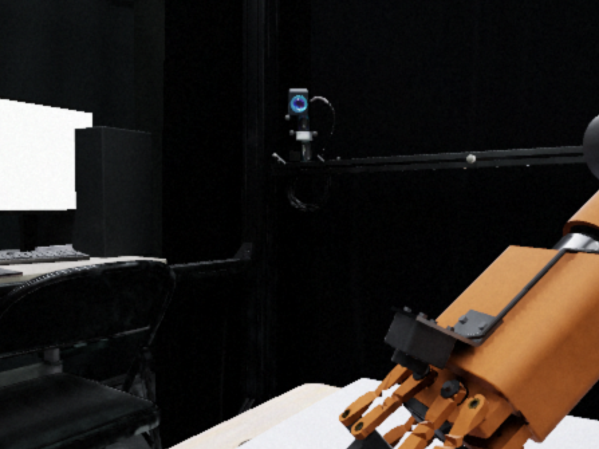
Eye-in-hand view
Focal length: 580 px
[INFO] 3D dist the folding chair near 52,402 to the keyboard near 38,258: 0.4 metres
[INFO] the folding chair near 52,402 camera range: 1.4 metres
[INFO] depth diff the point at 418,66 - the point at 546,410: 1.4 metres
